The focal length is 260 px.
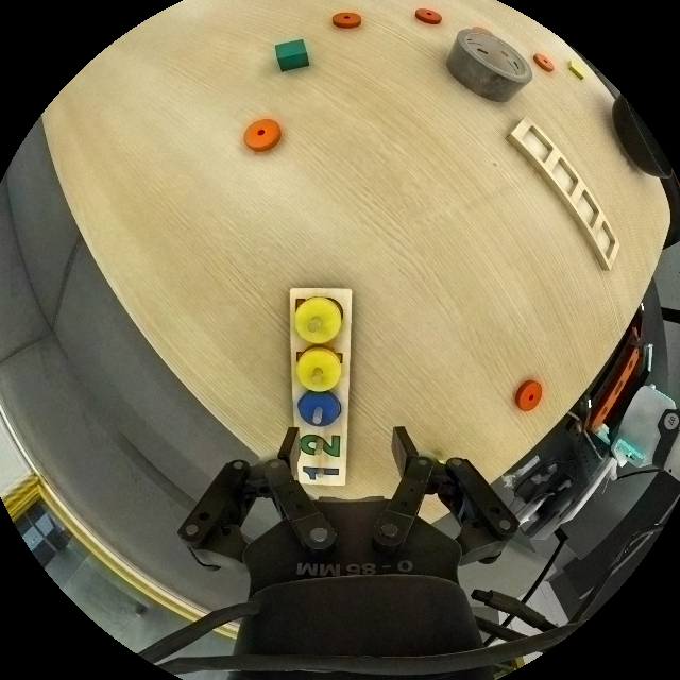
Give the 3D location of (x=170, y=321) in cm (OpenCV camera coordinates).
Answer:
(-18.5, -2.0, 23.9)

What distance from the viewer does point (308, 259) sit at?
0.223 metres

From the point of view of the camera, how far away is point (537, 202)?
19.8cm

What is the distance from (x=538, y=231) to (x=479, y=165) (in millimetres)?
95

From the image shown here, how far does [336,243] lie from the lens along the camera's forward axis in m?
0.219

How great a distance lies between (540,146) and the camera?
17.6cm

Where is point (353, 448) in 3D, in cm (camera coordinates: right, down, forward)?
(1.5, 11.9, 26.5)

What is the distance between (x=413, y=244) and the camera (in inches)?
8.55

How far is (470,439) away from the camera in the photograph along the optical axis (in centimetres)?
26.1

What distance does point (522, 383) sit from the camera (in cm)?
24.4

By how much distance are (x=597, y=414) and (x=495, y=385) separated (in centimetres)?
31.5

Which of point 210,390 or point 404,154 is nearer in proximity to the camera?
point 404,154

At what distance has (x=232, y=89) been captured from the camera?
0.177 metres

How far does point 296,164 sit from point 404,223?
0.382 feet

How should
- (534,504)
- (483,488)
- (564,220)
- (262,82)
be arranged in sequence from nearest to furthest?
(483,488) → (262,82) → (564,220) → (534,504)

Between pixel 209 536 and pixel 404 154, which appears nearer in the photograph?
pixel 209 536
